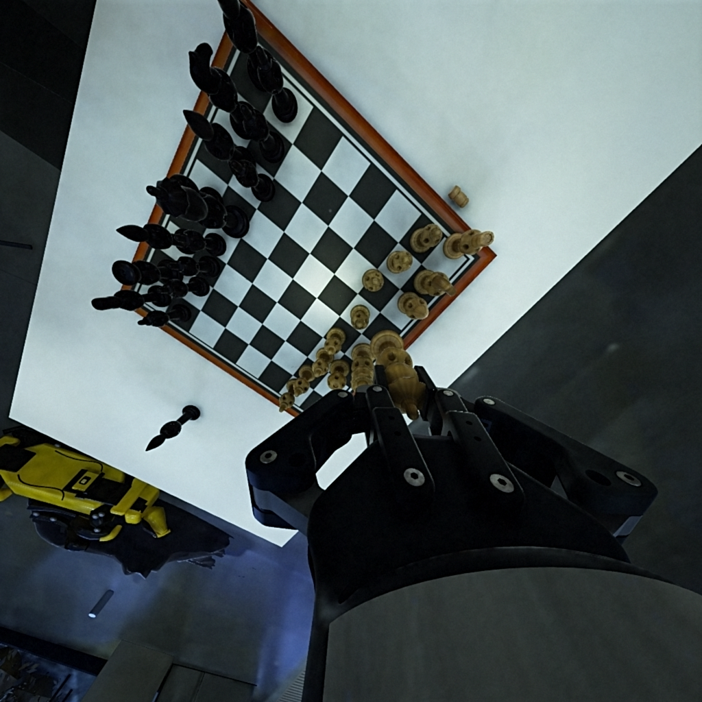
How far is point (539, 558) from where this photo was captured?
0.031 m

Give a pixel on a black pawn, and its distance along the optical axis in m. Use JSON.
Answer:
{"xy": [186, 239], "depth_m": 0.232}

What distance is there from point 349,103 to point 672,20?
314 millimetres

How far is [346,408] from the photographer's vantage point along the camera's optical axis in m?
0.109

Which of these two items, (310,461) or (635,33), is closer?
(310,461)

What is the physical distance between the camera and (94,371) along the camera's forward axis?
372 mm

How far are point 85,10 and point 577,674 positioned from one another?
1.167m

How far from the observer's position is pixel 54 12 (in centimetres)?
52.6

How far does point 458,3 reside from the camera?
0.214m

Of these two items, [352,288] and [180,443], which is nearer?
[352,288]

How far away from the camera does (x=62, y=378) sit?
380mm

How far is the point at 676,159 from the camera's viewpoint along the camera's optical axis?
0.246 meters

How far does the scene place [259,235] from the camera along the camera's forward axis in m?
0.280

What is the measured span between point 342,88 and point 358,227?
0.449 ft

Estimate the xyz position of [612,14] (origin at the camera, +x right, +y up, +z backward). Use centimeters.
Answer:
(25.0, 32.1, -21.2)

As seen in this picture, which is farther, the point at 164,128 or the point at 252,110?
the point at 164,128

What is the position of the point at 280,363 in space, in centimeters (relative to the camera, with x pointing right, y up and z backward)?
(-10.7, -1.9, -33.9)

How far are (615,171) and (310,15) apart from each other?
367 mm

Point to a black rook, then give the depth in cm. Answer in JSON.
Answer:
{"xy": [132, 304], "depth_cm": 26.4}
